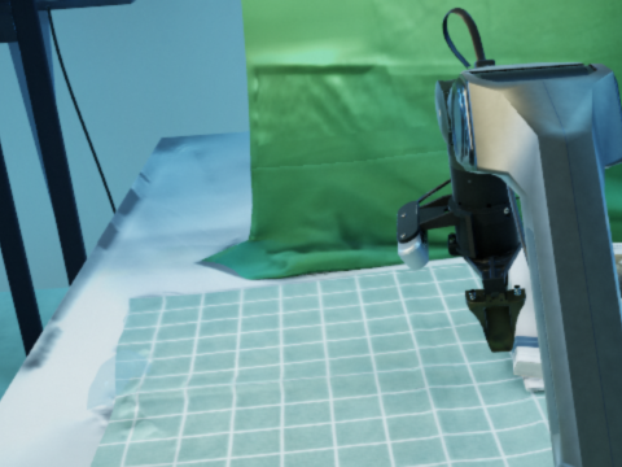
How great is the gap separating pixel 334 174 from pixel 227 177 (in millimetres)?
429

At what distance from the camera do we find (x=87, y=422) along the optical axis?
0.868 m

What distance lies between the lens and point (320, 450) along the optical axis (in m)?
0.789

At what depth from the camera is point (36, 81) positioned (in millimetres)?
2107

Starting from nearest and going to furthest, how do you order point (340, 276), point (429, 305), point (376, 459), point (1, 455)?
1. point (376, 459)
2. point (1, 455)
3. point (429, 305)
4. point (340, 276)

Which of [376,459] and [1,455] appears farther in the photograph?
[1,455]

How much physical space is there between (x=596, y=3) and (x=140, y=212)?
738 millimetres

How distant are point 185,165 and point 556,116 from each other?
116.8 centimetres

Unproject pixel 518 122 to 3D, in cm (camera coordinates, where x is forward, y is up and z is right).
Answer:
(50.5, 6.3, 11.8)

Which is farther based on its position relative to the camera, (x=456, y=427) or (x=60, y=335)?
(x=60, y=335)

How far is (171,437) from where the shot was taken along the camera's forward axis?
32.53 inches

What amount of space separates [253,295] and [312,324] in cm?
11.5

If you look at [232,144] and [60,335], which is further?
[232,144]

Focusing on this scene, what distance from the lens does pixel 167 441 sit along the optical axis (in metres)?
0.821

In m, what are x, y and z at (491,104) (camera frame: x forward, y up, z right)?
(0.526, 0.076, 0.107)

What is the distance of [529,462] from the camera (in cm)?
74.5

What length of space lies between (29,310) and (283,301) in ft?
4.751

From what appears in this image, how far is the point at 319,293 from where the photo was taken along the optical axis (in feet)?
3.539

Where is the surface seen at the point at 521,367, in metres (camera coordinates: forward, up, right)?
(0.848, -0.128, 0.201)

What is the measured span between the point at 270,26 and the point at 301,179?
19.4cm

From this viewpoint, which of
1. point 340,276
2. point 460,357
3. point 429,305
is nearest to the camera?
point 460,357

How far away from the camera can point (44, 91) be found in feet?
6.940

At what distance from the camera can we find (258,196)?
115.3 cm
